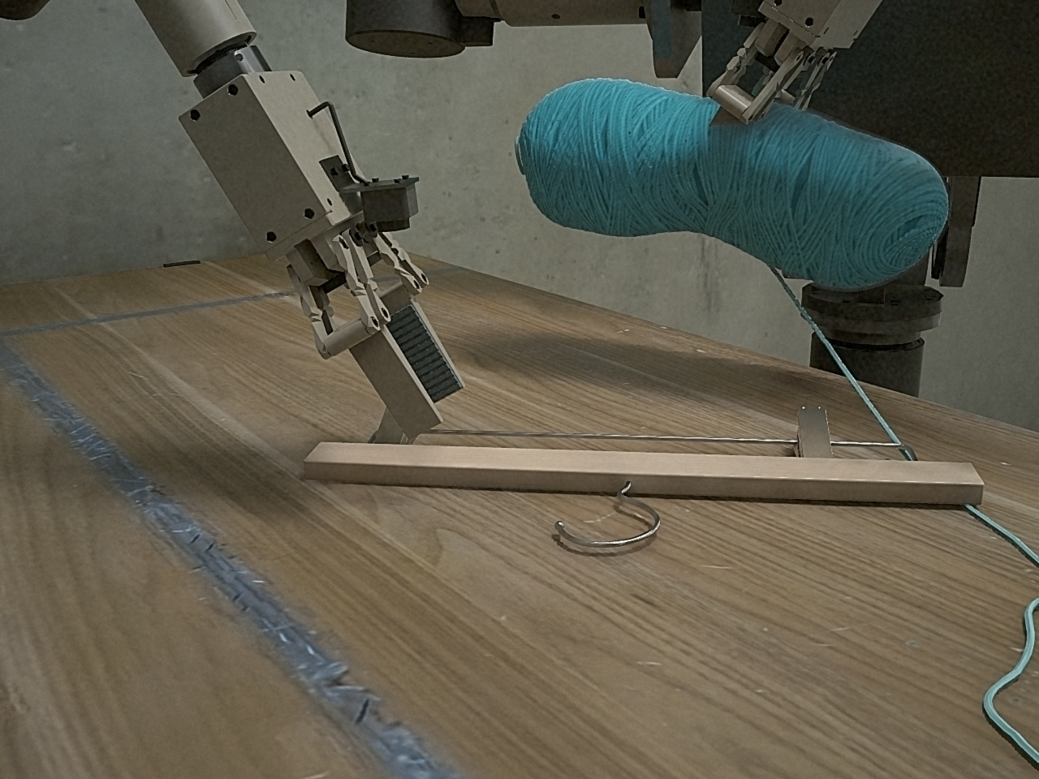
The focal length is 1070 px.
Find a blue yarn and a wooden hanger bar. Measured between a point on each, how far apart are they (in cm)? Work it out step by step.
Blue yarn: at (809, 228), depth ≈ 64.6 cm
Wooden hanger bar: at (692, 470), depth ≈ 55.9 cm
Difference in the image plane ≈ 16.4 cm
Depth difference = 64.6 - 55.9 = 8.7 cm
Total distance = √(difference in the image plane² + depth difference²) = √(16.4² + 8.7²) = 18.6 cm
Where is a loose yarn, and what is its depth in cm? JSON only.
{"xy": [1018, 741], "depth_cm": 35.6}
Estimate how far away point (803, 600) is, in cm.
45.4
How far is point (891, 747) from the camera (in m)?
0.358
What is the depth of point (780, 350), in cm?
182.2
